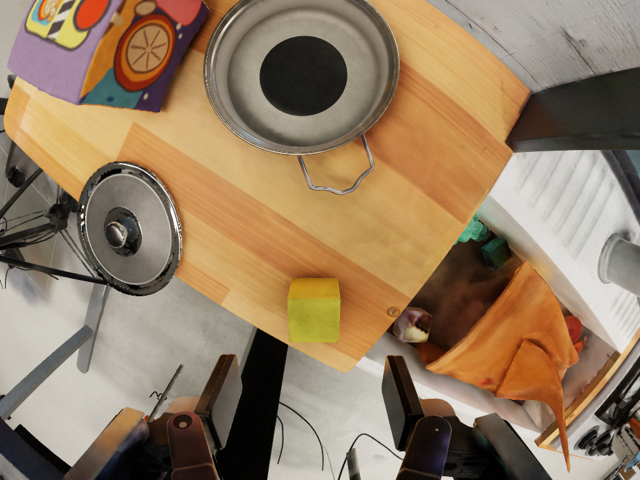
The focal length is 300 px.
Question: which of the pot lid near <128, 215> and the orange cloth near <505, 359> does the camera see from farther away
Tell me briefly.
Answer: the orange cloth

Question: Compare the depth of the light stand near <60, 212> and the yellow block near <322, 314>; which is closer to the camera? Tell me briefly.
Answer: The yellow block is nearer.

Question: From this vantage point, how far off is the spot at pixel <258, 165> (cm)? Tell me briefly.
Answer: 17.0 cm.

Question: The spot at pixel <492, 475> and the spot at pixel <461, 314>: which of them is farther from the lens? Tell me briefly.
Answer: The more distant is the spot at pixel <461, 314>.

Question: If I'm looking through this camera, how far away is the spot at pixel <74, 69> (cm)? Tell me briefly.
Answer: It's about 8.0 cm away.

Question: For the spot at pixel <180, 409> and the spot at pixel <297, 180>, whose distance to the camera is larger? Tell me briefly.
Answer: The more distant is the spot at pixel <297, 180>.

